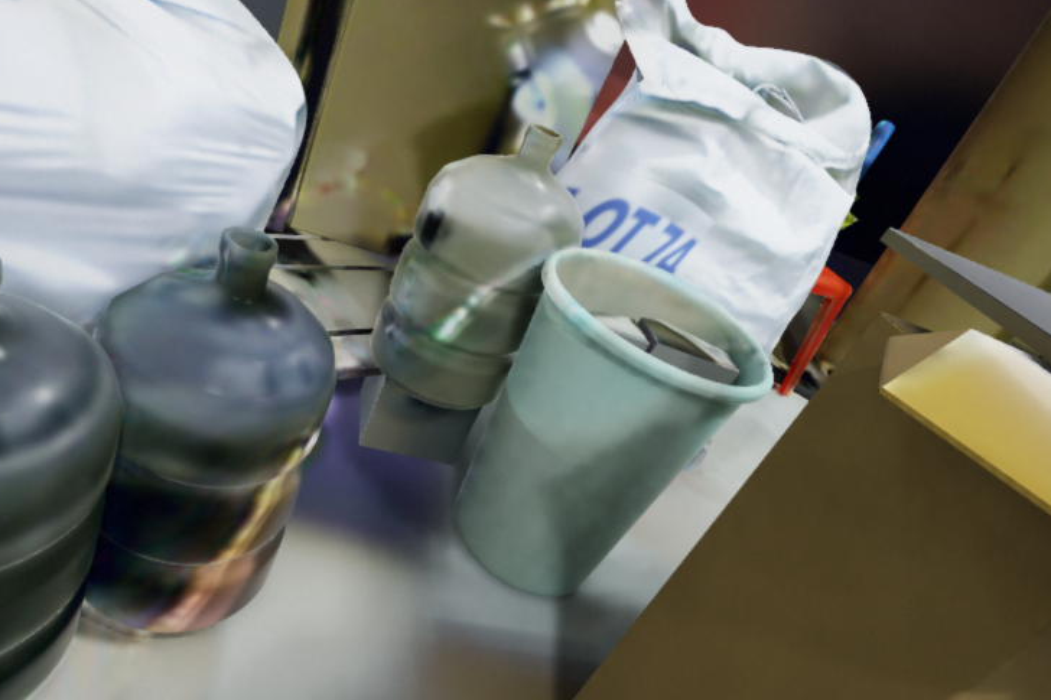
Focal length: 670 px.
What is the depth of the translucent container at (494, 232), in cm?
109.2
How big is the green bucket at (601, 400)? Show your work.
Actual size ≈ 57.3 cm
Edge pixels: (457, 530), (694, 287)
Size in the image = √((694 - 457)² + (530 - 287)²) = 339 px
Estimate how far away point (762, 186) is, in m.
1.151
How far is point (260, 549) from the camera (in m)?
0.838
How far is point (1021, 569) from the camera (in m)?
0.427
